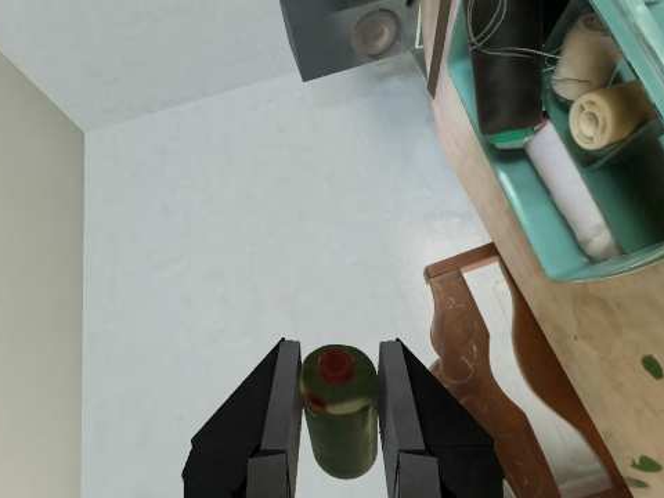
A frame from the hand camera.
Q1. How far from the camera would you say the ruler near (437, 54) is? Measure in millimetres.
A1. 515 millimeters

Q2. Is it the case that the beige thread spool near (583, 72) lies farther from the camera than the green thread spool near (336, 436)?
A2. yes

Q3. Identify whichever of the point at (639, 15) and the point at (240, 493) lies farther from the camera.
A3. the point at (639, 15)

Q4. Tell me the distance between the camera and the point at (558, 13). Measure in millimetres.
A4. 255 millimeters

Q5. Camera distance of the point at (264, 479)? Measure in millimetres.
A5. 79 millimeters

